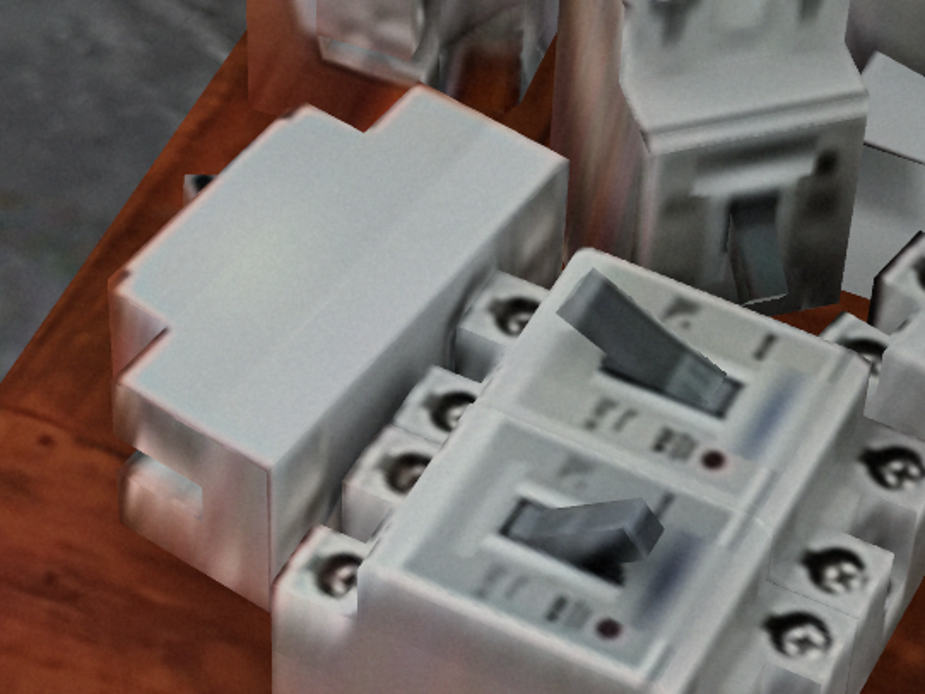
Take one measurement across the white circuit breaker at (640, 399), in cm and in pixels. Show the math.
Real span ≈ 7.4 cm
Opposite edges: (480, 291), (917, 586)
Apparent span = √((917 - 480)² + (586 - 291)²) = 527 px
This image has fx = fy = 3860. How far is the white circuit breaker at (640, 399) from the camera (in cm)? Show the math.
Depth = focal length × real span / apparent span = 3860 × 7.4 / 527 = 54.2 cm
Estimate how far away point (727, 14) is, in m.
0.539
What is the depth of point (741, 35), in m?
0.538
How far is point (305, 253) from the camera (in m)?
0.550
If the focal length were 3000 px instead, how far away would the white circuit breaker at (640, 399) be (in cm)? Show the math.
Depth = focal length × real span / apparent span = 3000 × 7.4 / 527 = 42.1 cm
